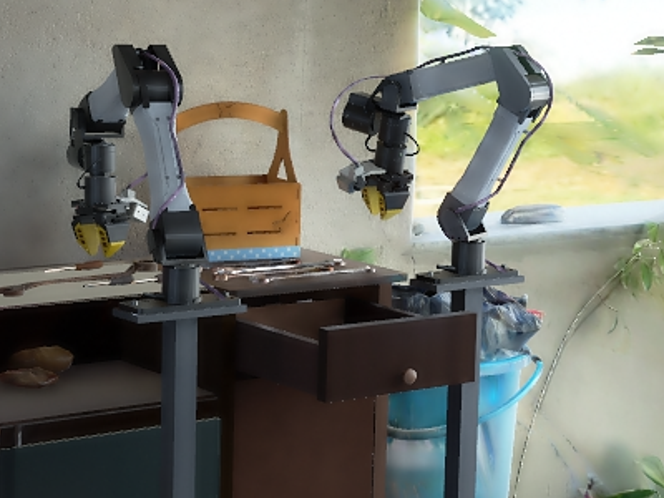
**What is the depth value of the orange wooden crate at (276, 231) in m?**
~4.08 m

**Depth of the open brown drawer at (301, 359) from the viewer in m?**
~3.55 m

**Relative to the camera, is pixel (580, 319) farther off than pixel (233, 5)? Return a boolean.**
True

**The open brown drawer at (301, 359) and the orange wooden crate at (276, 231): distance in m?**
~0.58 m

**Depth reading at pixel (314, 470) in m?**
~3.87 m

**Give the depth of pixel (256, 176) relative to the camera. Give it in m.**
~4.10 m

